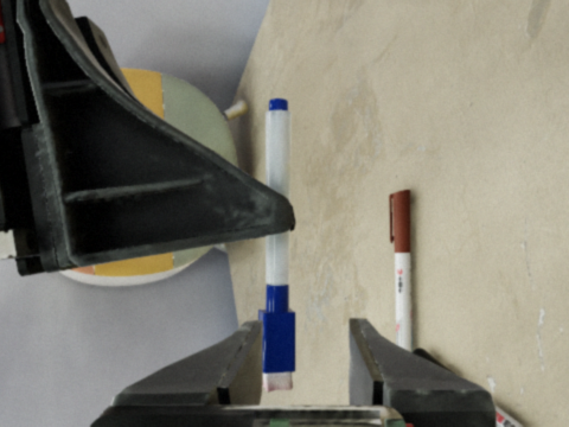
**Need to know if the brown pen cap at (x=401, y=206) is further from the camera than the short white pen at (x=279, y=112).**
Yep

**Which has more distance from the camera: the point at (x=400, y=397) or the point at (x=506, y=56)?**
I think the point at (x=506, y=56).

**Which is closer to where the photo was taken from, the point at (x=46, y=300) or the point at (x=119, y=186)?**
The point at (x=119, y=186) sits closer.

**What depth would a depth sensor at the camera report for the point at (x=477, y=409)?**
The camera is 4.7 inches from the point at (x=477, y=409).

